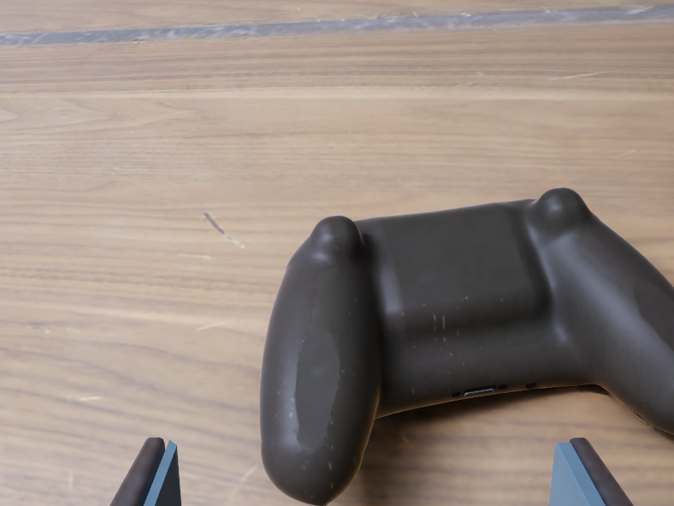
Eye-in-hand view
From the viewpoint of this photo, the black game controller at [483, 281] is 25.6 centimetres away.
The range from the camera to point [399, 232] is 26.5 centimetres.
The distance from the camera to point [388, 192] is 35.8 centimetres.
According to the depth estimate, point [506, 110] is 38.8 centimetres from the camera.
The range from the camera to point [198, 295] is 33.1 centimetres.
